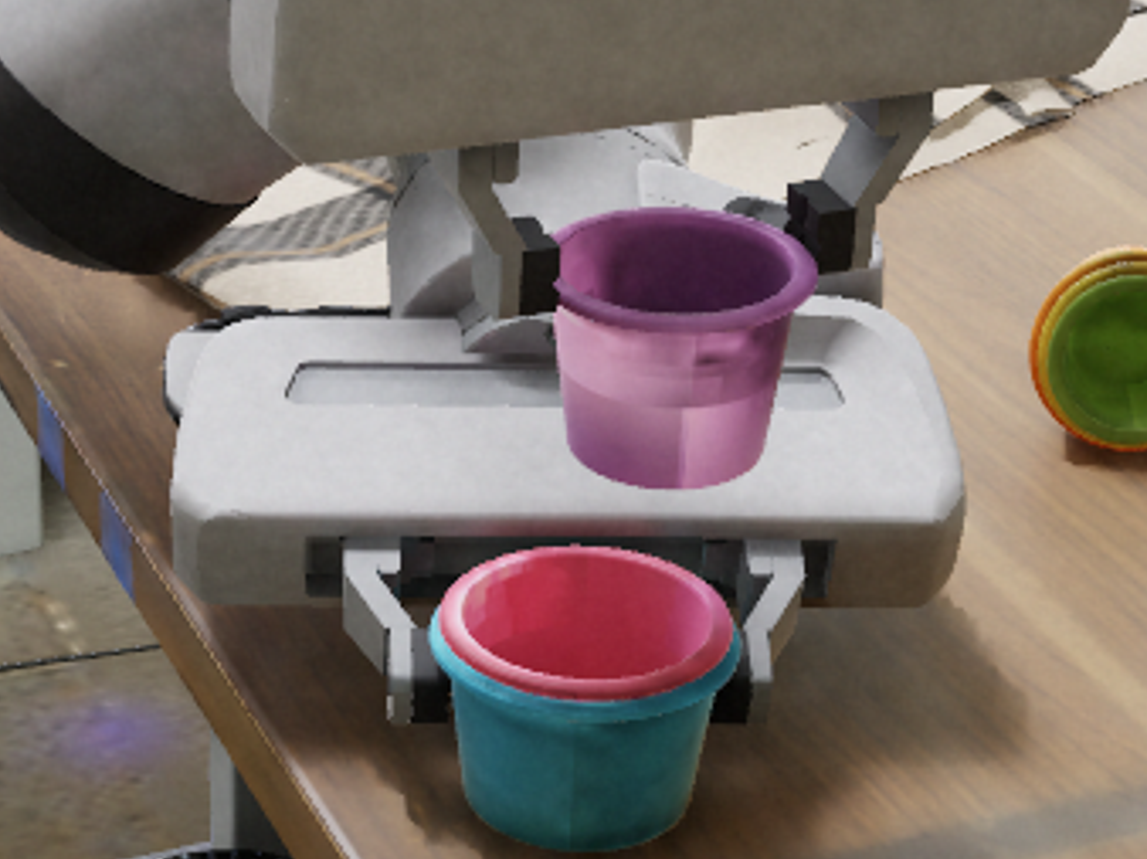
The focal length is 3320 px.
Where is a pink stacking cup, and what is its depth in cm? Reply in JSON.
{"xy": [622, 653], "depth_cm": 83.2}
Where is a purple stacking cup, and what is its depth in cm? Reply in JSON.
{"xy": [656, 402], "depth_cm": 74.6}
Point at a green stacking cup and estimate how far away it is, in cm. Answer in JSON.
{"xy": [1145, 351], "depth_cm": 100.9}
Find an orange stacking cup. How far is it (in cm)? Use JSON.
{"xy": [1094, 266], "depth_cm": 97.2}
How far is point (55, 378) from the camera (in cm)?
101.0
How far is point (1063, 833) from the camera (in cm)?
81.6
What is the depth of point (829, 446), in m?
0.846
